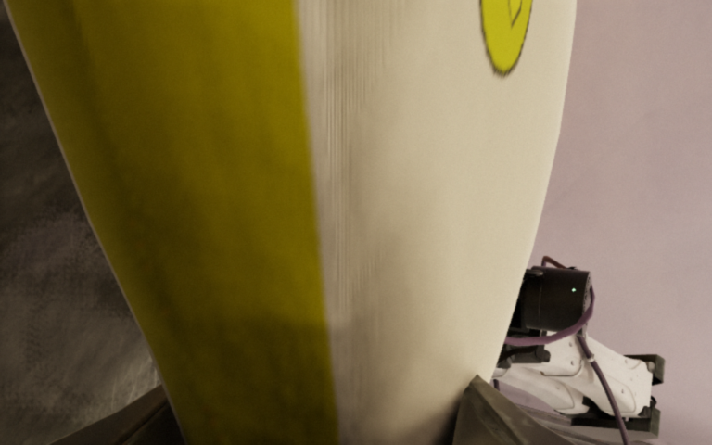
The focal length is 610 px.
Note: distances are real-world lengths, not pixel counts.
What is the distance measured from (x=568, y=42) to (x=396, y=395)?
104 mm

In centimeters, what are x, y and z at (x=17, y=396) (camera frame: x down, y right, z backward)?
(7.9, -15.5, -27.8)

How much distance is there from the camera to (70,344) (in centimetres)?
30.6

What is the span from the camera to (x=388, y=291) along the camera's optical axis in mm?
67

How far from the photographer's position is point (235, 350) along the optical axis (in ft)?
0.22

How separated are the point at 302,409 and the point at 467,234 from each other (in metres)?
0.04

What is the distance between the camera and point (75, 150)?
0.06 m

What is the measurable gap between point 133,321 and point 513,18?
0.32 m

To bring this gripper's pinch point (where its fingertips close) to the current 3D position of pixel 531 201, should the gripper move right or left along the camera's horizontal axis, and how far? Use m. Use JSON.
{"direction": "right", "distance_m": 0.044}

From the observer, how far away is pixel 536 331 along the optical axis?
57.0 centimetres

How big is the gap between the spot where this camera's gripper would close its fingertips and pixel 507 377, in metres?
0.64

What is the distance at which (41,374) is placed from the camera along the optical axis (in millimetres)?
290

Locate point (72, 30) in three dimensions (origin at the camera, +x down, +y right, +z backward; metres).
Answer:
(-0.014, -0.021, -0.045)

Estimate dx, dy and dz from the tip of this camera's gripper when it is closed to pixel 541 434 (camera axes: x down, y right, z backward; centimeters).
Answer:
(0.3, 3.6, 4.0)

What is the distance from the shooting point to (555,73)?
0.437 feet

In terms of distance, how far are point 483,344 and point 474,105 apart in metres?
0.07

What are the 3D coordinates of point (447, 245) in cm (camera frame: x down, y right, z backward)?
(0.3, 1.2, -8.2)

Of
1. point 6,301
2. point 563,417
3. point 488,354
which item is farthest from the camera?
point 563,417

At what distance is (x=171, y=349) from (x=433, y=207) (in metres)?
0.04

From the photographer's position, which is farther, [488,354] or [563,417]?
[563,417]

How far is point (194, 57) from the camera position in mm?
43

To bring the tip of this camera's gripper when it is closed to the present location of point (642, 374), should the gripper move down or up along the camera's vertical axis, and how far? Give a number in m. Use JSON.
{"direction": "down", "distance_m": 0.140}

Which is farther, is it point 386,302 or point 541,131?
point 541,131

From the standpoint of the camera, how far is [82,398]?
0.32 meters

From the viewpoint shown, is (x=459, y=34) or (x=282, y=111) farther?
(x=459, y=34)

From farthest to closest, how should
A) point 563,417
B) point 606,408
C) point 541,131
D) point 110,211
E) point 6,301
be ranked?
point 563,417, point 606,408, point 6,301, point 541,131, point 110,211

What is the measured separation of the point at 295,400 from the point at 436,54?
4.3 centimetres
